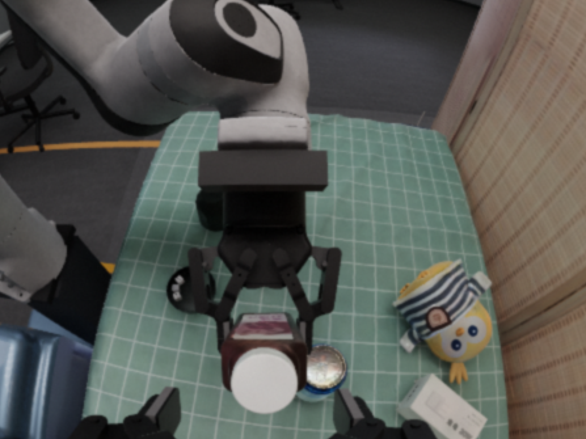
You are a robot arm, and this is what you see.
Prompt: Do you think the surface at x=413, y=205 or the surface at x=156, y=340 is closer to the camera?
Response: surface at x=156, y=340

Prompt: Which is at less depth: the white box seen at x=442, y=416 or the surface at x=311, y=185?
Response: surface at x=311, y=185

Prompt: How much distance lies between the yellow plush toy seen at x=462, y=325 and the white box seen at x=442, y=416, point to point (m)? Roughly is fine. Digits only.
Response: 0.13

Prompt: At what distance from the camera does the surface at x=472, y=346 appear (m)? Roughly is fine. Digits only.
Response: 0.42

